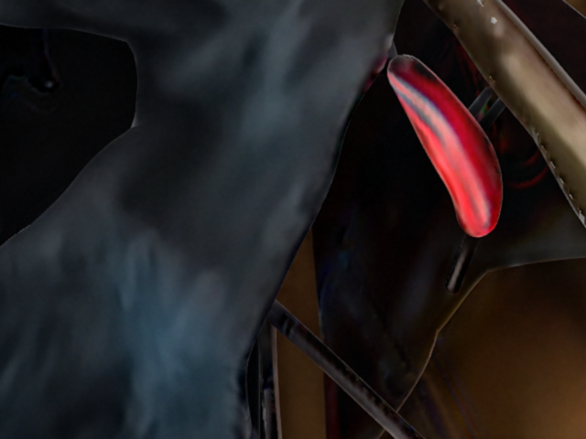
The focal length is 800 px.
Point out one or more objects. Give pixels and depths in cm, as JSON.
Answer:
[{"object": "red tool handle", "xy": [441, 133], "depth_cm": 27.2}]

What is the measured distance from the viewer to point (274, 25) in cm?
29.2

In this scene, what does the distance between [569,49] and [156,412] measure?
0.234 metres

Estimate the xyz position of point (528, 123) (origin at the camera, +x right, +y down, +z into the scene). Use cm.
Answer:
(8.3, -3.4, 28.1)

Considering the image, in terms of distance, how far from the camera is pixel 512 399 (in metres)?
0.291

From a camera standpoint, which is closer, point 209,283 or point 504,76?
point 209,283

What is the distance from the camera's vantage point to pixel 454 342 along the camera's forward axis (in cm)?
30.8

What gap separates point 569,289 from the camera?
0.310m

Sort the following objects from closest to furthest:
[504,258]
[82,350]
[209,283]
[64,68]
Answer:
[209,283]
[82,350]
[504,258]
[64,68]

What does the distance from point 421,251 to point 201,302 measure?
100 millimetres

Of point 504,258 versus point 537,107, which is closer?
point 537,107

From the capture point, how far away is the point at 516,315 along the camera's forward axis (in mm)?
309

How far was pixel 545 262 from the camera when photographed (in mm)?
319

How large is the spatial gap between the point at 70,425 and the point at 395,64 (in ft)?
0.546

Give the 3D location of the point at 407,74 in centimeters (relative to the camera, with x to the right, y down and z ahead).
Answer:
(4.0, -5.1, 28.1)

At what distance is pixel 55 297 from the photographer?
0.284 metres

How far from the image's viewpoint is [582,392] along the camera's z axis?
28.7 cm

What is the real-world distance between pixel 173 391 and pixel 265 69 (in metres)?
0.117
